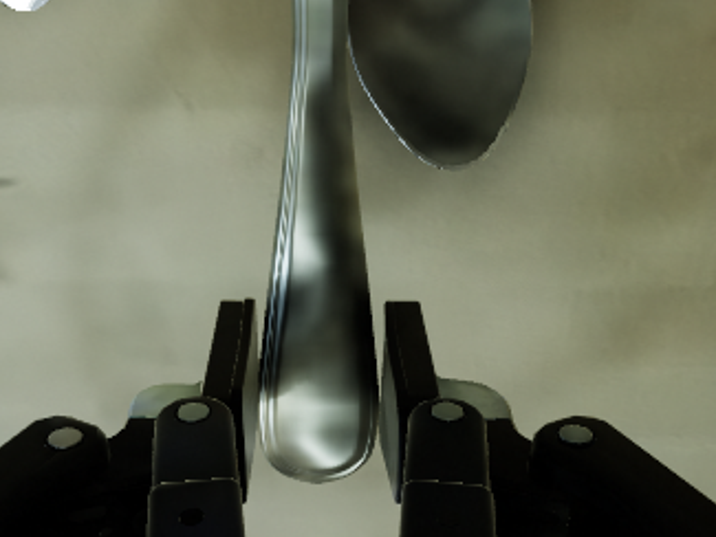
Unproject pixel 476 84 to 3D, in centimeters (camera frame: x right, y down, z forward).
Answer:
(2.7, -4.1, 23.0)

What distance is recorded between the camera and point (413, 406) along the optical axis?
0.165 m

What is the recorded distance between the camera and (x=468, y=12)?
228 mm

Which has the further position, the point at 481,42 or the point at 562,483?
the point at 481,42

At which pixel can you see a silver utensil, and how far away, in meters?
(307, 262), 0.187 meters

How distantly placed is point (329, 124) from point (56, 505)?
2.99 inches

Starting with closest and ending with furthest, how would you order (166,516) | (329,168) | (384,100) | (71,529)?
(166,516) → (71,529) → (329,168) → (384,100)

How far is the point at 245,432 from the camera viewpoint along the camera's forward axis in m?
0.169

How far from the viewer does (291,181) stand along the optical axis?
180 millimetres

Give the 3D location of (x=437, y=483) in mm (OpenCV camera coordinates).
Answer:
(10, 28, 135)

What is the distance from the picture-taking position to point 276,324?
0.633ft

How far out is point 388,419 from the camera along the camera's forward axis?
0.180 m

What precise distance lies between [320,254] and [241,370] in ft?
0.092

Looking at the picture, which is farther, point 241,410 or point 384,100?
point 384,100

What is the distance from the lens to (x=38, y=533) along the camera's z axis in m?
0.153

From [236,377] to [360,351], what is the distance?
0.034 meters

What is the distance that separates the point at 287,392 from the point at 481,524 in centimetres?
7.7

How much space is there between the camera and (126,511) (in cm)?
15.1
